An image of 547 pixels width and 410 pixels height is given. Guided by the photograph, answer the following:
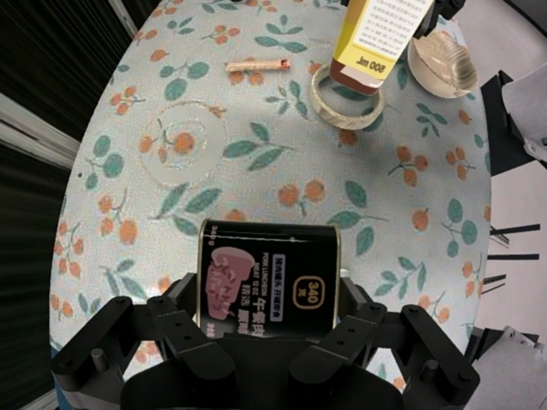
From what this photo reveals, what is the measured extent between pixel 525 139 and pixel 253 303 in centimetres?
52.6

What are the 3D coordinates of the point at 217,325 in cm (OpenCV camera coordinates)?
(-3.3, 7.2, 13.2)

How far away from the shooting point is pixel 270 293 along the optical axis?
0.136 metres

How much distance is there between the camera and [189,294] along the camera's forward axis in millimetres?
123

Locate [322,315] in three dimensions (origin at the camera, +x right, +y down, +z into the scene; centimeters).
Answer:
(2.9, 6.5, 13.3)

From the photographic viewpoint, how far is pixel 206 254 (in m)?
0.139

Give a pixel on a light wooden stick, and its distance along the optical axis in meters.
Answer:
[240, 67], 0.277 meters

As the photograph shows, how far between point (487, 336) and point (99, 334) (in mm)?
430

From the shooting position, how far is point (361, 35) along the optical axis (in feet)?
0.510

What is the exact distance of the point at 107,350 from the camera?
6.6cm

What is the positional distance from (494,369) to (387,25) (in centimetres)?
42.3

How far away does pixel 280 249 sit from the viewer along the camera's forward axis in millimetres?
140

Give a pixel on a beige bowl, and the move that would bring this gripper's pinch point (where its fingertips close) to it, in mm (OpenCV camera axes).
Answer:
[449,62], offset (282, -278, 124)

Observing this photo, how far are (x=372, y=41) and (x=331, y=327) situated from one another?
0.210 meters

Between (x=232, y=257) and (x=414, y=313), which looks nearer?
(x=414, y=313)

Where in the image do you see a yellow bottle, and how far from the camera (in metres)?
(366, 34), 0.152 metres

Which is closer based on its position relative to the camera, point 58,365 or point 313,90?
point 58,365

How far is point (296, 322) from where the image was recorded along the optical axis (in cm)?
13.3

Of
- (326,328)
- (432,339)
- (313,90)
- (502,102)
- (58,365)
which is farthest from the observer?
(502,102)

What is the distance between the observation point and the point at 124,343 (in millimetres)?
88
